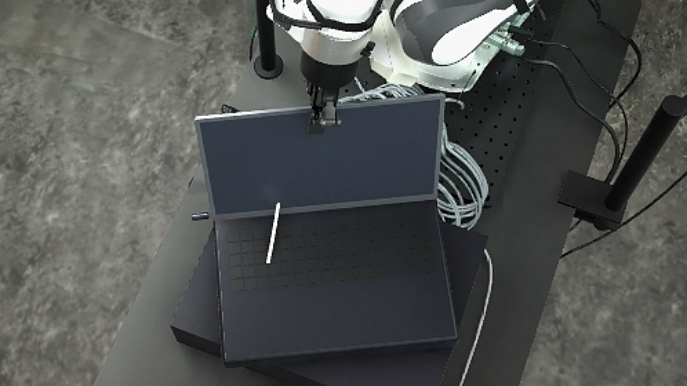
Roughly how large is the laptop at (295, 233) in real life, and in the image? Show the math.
Real span ~ 33.9 cm
Opposite edges: (213, 242), (439, 220)
Span in pixels = sqrt((439 - 213)**2 + (242 - 220)**2) = 227 px
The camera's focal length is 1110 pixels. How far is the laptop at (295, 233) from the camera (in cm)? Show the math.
Depth = focal length * real span / span in pixels = 1110 * 33.9 / 227 = 165.8 cm
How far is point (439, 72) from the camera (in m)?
1.833
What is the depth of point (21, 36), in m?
3.110
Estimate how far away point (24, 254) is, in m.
2.835
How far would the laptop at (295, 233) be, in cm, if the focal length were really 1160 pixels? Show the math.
Depth = focal length * real span / span in pixels = 1160 * 33.9 / 227 = 173.2 cm
